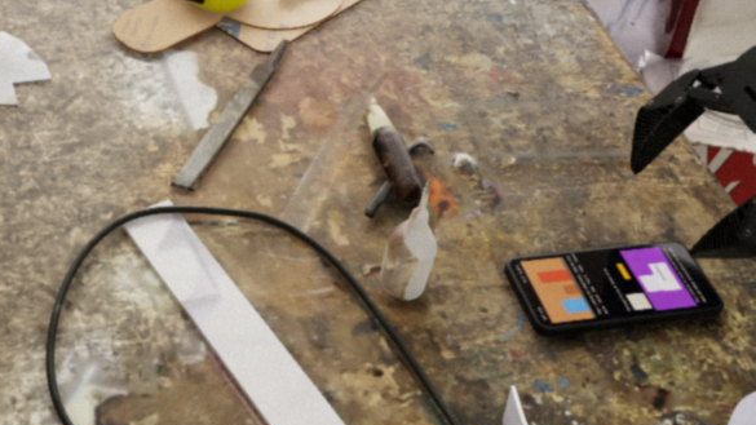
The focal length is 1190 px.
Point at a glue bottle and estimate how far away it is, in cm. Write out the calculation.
Pixel: (402, 274)
Opposite edges: (385, 252), (431, 267)
Size in pixels = sqrt((431 - 385)^2 + (267 - 252)^2) = 48 px
Actual size: about 3.8 cm
Distance from the camera = focal length * actual size / size in pixels = 1190 * 3.8 / 48 = 94.2 cm
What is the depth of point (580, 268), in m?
1.002
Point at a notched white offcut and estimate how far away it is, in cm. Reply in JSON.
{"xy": [12, 69], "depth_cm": 114.5}
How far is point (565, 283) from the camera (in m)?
0.986
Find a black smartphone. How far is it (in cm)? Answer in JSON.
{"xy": [628, 277], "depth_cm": 99.9}
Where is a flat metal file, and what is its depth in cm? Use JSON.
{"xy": [206, 159], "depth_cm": 106.9}
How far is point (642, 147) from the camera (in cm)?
96.7
